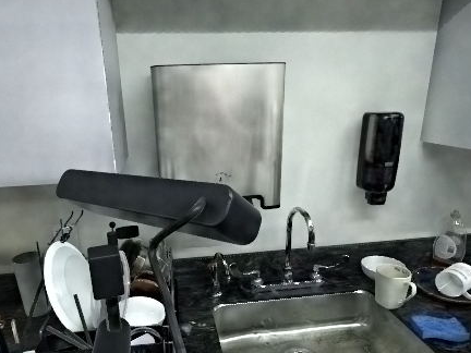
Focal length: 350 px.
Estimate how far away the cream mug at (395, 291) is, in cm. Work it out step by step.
True size ≈ 13.0 cm
Edge pixels: (395, 265), (395, 308)
Size in pixels = 308 - 265 = 43 px
Distance from the camera = focal length · true size / size in pixels = 350 · 13.0 / 43 = 105.8 cm
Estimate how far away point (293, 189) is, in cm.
116.2
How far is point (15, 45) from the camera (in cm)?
65.2
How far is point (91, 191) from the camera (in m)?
0.263
